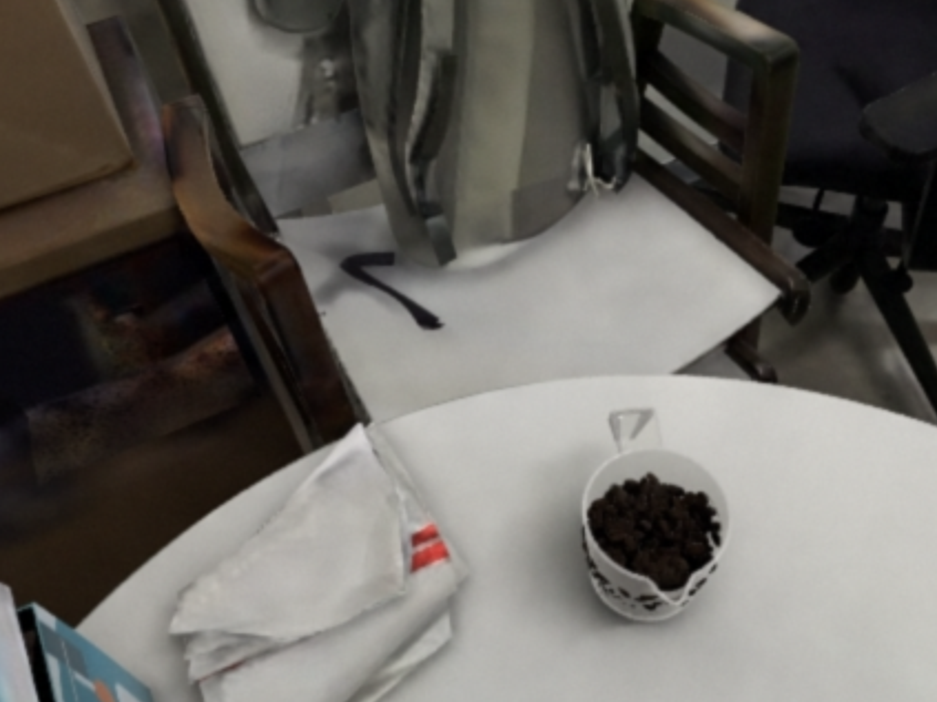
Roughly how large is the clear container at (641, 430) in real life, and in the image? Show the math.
Real size ≈ 10.4 cm
Opposite edges: (624, 615), (677, 451)
Apparent size = √((677 − 624)² + (615 − 451)²) = 172 px
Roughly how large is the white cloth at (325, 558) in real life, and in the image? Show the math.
Real size ≈ 15.7 cm
Opposite edges: (195, 681), (398, 491)
Apparent size = √((398 − 195)² + (681 − 491)²) = 278 px
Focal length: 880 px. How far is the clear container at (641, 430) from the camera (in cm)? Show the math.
Distance = focal length × real size ÷ apparent size = 880 × 10.4 ÷ 172 = 53.2 cm
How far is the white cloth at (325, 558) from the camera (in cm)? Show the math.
Distance = focal length × real size ÷ apparent size = 880 × 15.7 ÷ 278 = 49.7 cm
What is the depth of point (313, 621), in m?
0.51
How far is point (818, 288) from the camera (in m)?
1.61
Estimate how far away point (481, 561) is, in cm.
57.4
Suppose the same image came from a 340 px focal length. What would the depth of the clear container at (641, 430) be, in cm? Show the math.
Distance = focal length × real size ÷ apparent size = 340 × 10.4 ÷ 172 = 20.6 cm
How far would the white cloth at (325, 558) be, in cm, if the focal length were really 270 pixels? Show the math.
Distance = focal length × real size ÷ apparent size = 270 × 15.7 ÷ 278 = 15.2 cm
